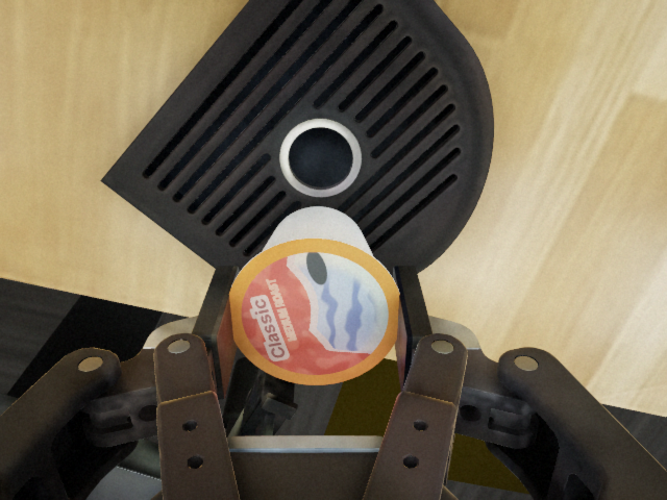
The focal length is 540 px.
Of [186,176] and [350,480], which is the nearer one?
[350,480]

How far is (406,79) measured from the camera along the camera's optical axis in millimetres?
174

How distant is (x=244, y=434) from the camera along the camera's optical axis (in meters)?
0.347

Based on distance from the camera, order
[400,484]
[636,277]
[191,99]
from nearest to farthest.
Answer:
[400,484], [191,99], [636,277]

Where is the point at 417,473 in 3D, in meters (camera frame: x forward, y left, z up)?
(0.091, -0.014, -0.038)

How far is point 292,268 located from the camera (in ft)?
0.485

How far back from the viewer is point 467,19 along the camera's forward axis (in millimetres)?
193

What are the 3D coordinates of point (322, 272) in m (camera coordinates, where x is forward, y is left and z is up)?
(0.149, 0.003, -0.006)

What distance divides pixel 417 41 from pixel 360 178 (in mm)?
49

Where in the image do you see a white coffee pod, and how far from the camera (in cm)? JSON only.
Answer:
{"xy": [329, 281], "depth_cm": 15.0}

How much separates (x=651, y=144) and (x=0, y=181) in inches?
10.42

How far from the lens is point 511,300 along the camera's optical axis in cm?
25.0

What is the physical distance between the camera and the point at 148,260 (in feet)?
0.783

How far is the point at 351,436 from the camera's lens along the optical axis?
0.343 ft

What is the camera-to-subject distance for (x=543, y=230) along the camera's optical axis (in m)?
0.233

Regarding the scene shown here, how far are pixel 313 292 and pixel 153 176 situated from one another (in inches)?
3.07

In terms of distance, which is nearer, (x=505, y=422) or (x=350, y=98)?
(x=505, y=422)

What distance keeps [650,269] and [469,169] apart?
0.382ft
